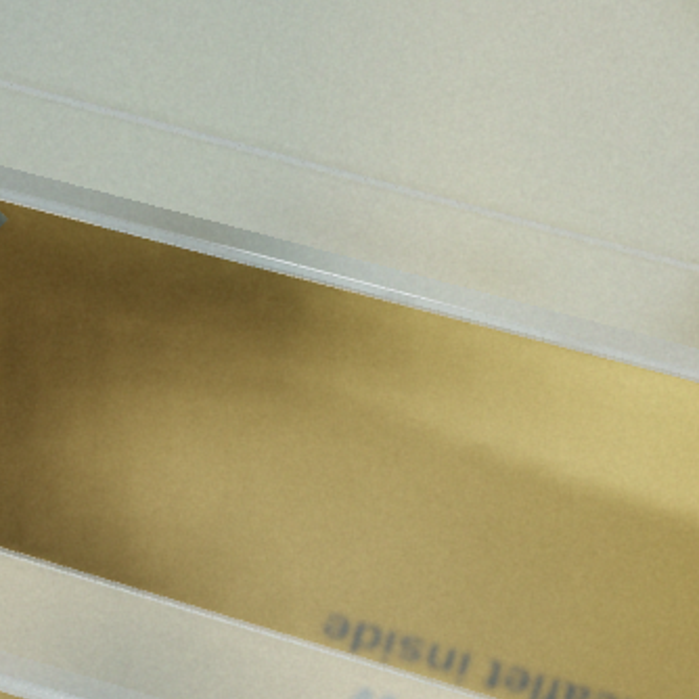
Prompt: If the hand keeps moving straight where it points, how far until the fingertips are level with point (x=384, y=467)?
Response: Approximately 5 inches

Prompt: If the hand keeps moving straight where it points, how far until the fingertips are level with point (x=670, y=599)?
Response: Approximately 4 inches

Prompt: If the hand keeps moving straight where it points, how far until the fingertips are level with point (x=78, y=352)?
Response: Approximately 5 inches

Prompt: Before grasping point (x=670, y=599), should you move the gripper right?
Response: Yep

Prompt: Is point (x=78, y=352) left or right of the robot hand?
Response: Left

